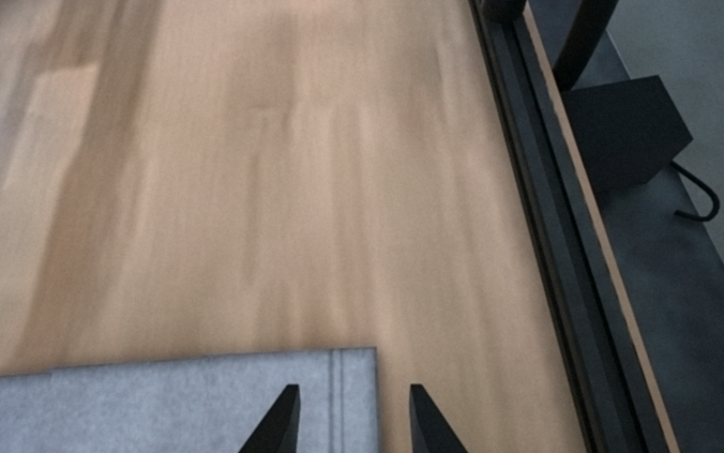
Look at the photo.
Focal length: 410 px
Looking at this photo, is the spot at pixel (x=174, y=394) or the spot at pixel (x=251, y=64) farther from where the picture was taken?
the spot at pixel (x=251, y=64)

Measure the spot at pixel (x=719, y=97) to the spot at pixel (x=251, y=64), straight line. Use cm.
about 124.6 centimeters

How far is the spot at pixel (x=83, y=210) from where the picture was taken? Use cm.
about 22.3 centimeters

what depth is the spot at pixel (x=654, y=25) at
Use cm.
about 112.5 centimeters

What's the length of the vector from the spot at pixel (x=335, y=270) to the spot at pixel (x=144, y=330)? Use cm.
about 9.4 centimeters

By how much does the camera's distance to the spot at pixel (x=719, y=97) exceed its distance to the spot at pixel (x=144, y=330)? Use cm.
about 82.5 centimeters

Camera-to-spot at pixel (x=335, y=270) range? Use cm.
about 19.2 centimeters

